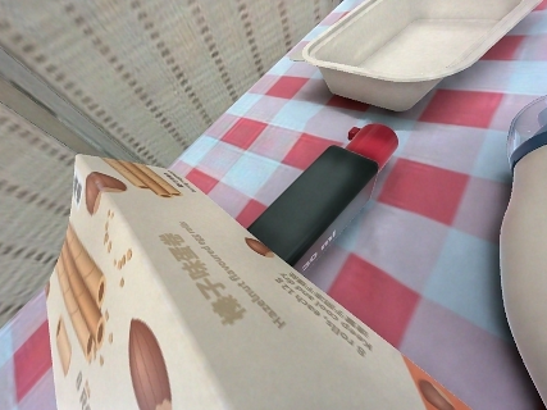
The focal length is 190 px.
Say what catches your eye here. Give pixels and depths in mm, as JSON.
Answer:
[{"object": "black bottle", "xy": [291, 232], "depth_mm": 93}]

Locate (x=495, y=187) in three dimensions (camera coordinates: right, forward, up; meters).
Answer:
(0.127, 0.114, 0.010)

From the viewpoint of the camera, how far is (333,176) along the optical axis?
103 millimetres

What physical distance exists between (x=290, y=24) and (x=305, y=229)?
0.415m

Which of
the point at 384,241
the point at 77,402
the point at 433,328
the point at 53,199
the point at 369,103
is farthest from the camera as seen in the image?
the point at 53,199

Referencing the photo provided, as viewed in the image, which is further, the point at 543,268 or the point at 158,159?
the point at 158,159

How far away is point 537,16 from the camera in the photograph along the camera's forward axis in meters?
0.176

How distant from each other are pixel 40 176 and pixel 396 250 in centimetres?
42.5

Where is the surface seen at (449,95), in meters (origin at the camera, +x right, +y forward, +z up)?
(0.139, 0.157, 0.087)

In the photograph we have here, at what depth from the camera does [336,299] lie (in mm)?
106

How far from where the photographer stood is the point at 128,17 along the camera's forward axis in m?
0.241

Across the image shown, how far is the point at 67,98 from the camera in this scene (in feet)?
0.853

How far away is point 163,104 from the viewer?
322 millimetres

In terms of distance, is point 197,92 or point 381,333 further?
point 197,92

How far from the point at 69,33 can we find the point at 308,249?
0.377 m

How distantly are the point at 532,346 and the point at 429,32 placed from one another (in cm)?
27.6

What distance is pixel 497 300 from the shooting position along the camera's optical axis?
90 mm

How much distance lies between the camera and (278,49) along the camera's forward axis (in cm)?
35.7
